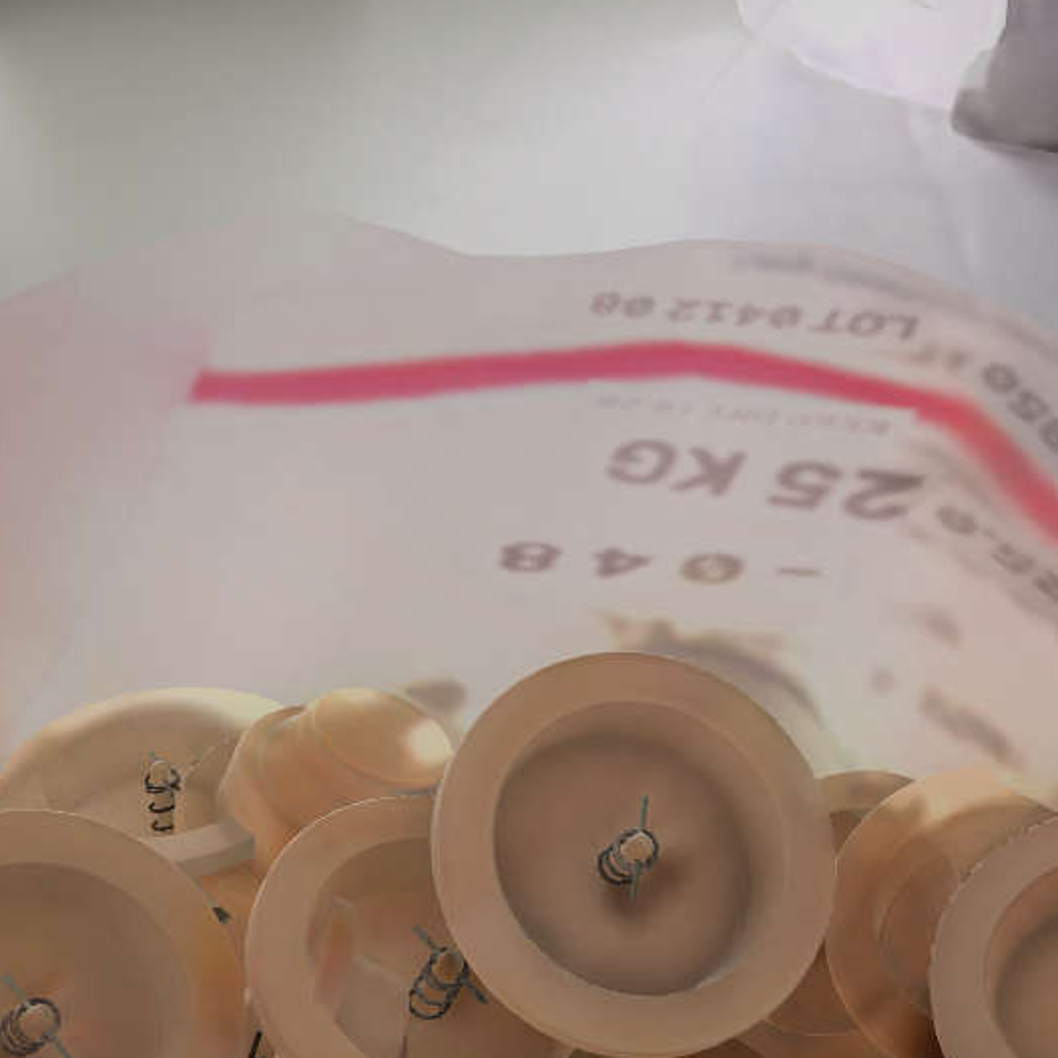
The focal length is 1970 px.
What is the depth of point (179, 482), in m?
0.506
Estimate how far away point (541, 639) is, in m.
0.502
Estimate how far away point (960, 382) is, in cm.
42.8
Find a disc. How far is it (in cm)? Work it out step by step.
Pixel: (635, 906)
Opposite edges: (485, 708), (780, 1003)
Apparent span = √((780 - 485)² + (1003 - 708)²) = 417 px
Physical span ≈ 7.9 cm
Depth = focal length · physical span / apparent span = 1970 · 7.9 / 417 = 37.3 cm
